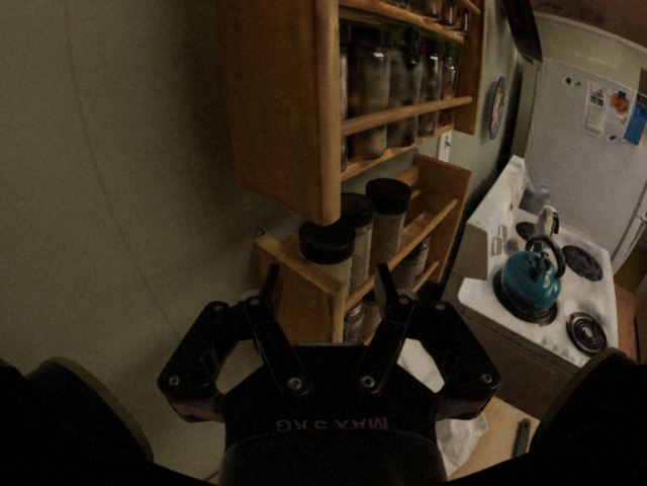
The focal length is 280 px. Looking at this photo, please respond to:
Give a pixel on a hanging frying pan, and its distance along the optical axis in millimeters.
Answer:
[527, 48], 311 millimeters

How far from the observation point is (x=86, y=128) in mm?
112

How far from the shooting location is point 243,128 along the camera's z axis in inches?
6.90

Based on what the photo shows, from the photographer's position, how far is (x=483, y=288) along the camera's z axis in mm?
741

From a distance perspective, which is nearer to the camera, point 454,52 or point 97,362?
point 97,362

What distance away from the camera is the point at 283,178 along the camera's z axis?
0.17m

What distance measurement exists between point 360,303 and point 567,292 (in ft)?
2.80

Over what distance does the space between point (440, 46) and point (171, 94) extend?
0.24 metres

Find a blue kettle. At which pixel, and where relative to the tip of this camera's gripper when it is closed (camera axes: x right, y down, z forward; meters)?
(519,281), offset (0.533, 0.089, 0.449)

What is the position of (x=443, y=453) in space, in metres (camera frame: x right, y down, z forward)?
(0.204, 0.358, 0.356)

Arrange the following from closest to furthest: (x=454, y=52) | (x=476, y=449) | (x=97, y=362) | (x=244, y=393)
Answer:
(x=244, y=393) < (x=97, y=362) < (x=454, y=52) < (x=476, y=449)

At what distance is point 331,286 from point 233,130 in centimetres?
13.5

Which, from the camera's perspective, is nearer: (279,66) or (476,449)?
(279,66)

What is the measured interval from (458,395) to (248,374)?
307 mm

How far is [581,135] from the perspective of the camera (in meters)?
0.78

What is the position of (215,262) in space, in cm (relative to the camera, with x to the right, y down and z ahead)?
(-9.2, 1.7, 22.8)

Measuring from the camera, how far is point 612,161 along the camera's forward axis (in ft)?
2.35

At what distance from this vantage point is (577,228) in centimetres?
96.2

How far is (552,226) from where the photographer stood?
83.6cm
